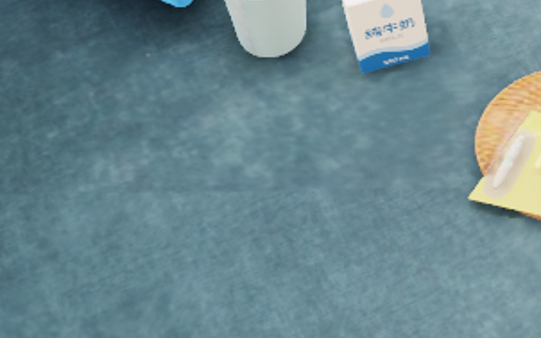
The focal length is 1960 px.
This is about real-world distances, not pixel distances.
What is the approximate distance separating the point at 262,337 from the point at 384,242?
0.437ft

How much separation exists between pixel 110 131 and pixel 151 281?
0.547ft

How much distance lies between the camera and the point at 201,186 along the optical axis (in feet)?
5.719

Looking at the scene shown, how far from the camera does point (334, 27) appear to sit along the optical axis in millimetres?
1810

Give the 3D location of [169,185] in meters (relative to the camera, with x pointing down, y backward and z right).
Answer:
(0.014, -1.750, -0.090)

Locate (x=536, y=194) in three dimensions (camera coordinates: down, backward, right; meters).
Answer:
(0.021, -1.666, 0.226)

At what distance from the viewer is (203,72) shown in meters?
1.810

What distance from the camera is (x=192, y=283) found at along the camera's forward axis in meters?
1.692

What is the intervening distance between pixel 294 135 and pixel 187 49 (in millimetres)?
147

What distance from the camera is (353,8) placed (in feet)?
5.554

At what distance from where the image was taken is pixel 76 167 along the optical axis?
5.834ft

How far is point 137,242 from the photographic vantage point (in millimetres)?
1724

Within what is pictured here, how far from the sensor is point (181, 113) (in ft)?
5.870

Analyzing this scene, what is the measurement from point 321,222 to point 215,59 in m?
0.209

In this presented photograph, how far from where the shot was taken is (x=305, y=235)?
169.8 centimetres

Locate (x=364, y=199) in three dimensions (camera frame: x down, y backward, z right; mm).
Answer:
(26, -1706, 82)

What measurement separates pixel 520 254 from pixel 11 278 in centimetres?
44.5
